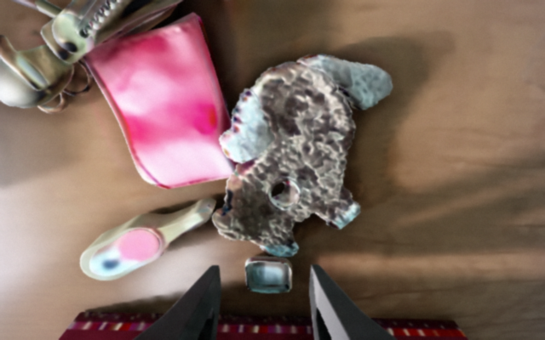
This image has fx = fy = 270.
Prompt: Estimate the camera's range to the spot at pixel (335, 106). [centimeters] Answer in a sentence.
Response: From the lens, the spot at pixel (335, 106) is about 8.5 centimeters away.

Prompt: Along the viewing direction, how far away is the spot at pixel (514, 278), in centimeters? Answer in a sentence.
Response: The estimated depth of the spot at pixel (514, 278) from the camera is 12.1 centimeters.

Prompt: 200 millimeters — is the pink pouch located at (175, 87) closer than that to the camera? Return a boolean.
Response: True

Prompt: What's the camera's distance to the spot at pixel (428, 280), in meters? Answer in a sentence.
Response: Relative to the camera, the spot at pixel (428, 280) sits at a depth of 0.121 meters.

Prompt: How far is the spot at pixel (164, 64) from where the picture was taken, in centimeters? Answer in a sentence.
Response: Measured from the camera, the spot at pixel (164, 64) is 7.8 centimeters away.

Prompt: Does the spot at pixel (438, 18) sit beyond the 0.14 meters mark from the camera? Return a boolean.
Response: False

